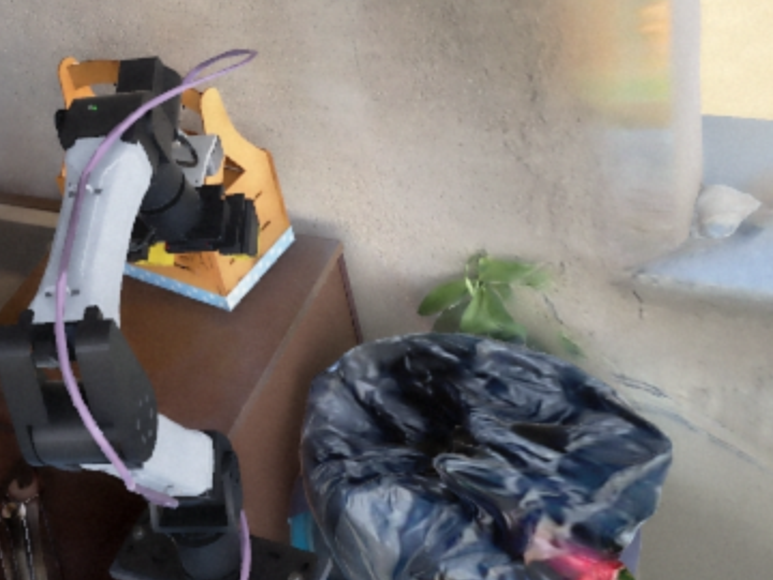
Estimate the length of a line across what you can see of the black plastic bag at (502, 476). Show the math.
Physical size: about 39.2 cm
Edges: (299, 476), (667, 476)
Apparent size = 667 - 299 = 368 px
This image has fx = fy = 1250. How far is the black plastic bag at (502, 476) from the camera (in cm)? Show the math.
Depth = focal length * physical size / apparent size = 1250 * 39.2 / 368 = 133.2 cm
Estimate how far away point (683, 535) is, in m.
1.687
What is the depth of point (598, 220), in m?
1.436
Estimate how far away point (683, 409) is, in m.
1.548
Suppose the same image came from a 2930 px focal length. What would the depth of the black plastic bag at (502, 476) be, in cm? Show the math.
Depth = focal length * physical size / apparent size = 2930 * 39.2 / 368 = 312.1 cm
